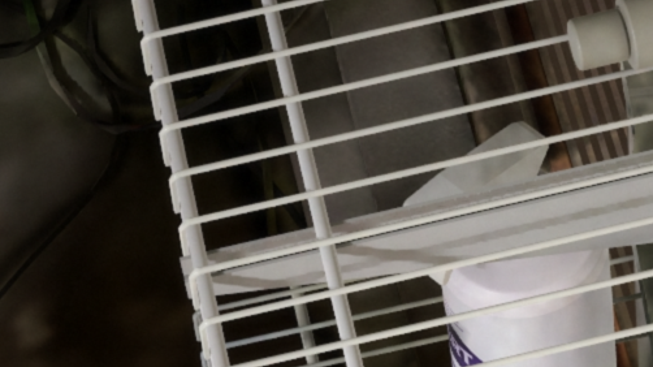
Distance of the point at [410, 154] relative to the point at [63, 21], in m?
Around 0.52 metres.
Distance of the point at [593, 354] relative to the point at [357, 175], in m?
Around 1.74 metres.
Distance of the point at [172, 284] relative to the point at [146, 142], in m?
Around 0.18 metres.
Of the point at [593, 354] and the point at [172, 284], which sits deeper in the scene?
The point at [172, 284] is more distant.
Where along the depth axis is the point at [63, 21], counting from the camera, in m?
It's 3.59 metres away.
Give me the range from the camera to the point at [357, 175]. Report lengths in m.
The camera is 3.40 metres from the point at [357, 175].
